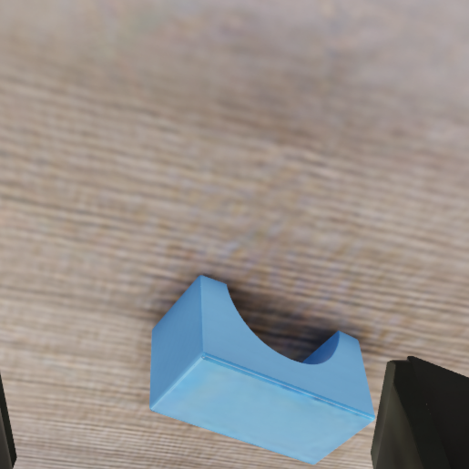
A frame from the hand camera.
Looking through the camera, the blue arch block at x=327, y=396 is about 216 mm away.
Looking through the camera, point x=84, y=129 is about 190 mm away.
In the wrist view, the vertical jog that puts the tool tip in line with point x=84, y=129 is 2 mm up.
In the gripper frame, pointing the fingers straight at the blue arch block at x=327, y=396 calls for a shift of 39 mm right and 74 mm down.
